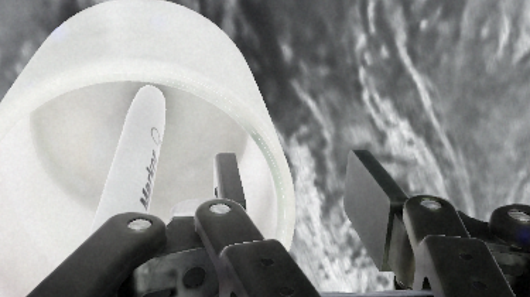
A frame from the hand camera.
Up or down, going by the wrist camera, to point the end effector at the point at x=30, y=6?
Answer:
up
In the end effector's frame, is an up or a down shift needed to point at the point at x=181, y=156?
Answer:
down
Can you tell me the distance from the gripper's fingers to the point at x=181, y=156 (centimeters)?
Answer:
7.8
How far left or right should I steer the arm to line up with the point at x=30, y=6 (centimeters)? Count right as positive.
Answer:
-9.6
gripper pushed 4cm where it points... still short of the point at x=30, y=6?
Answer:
Yep
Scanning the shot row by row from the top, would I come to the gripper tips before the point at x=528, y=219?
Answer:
Yep
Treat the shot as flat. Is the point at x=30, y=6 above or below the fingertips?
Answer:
Above
